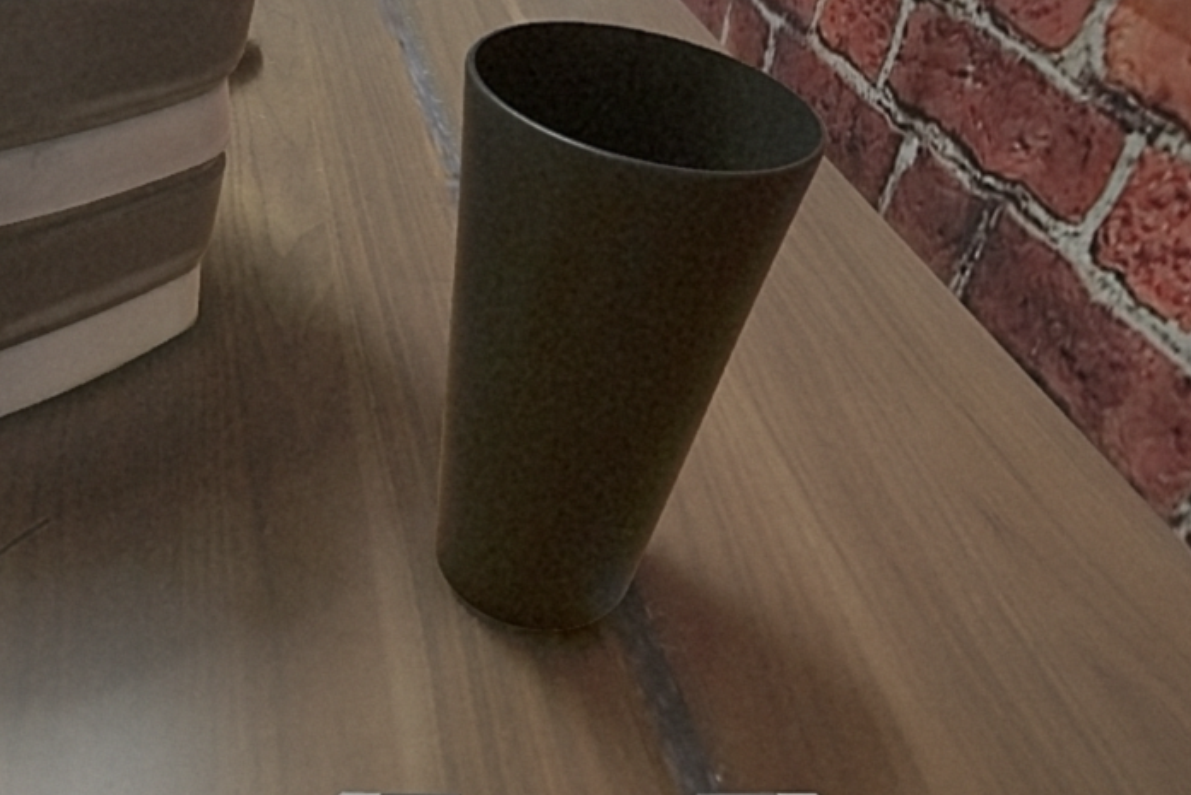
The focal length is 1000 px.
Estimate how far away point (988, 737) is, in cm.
33.2
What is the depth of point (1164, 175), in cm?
45.1
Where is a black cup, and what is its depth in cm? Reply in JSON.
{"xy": [650, 240], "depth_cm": 22.3}
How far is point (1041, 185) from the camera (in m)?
0.516
